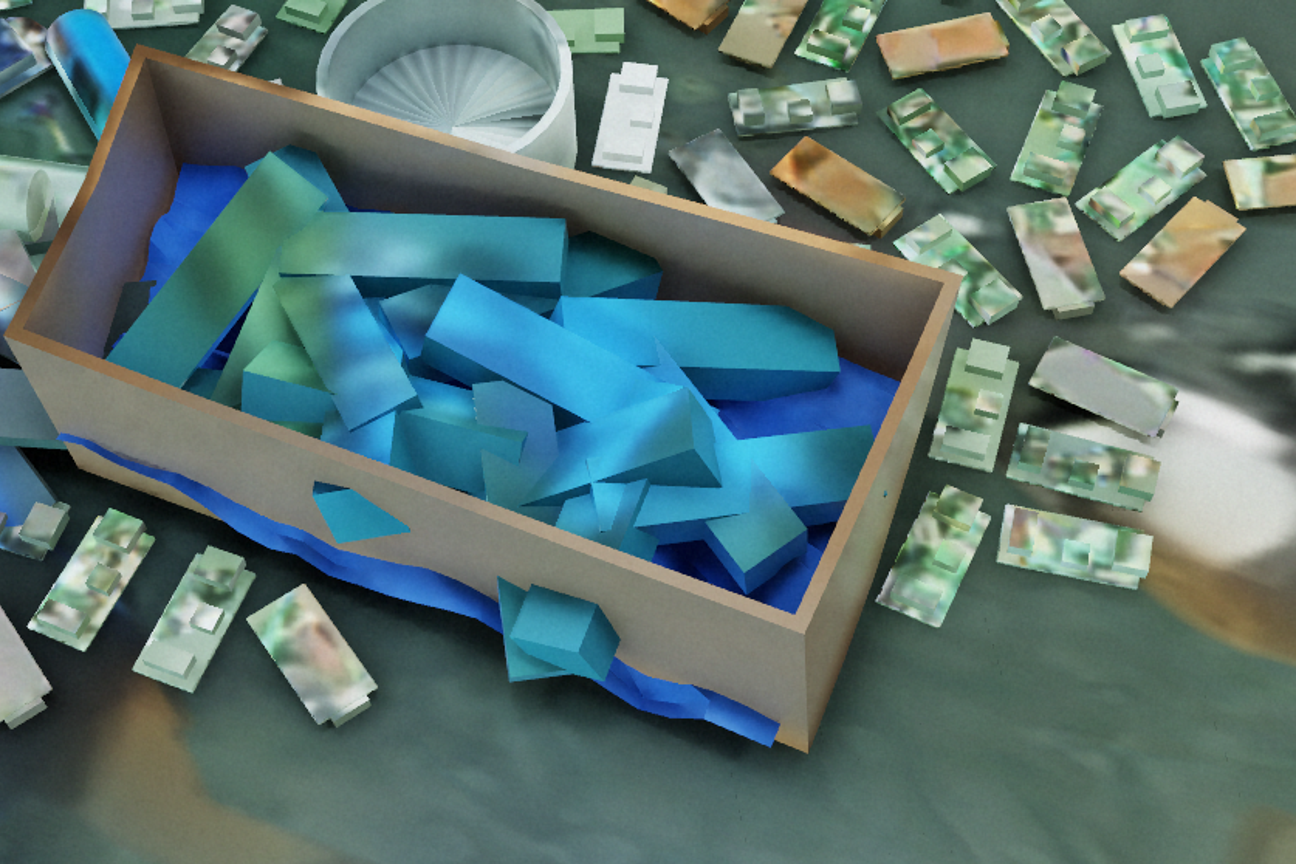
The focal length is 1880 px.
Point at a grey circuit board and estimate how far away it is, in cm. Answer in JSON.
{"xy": [1097, 383], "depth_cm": 43.4}
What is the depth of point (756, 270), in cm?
40.7
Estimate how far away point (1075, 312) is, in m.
0.446
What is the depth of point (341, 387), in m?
0.396
